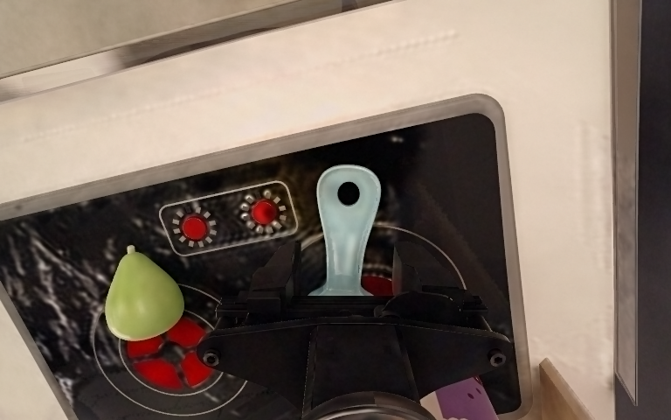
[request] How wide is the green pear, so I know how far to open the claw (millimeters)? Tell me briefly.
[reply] The green pear: about 35 mm.
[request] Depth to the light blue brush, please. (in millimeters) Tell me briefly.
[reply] That's 198 mm.
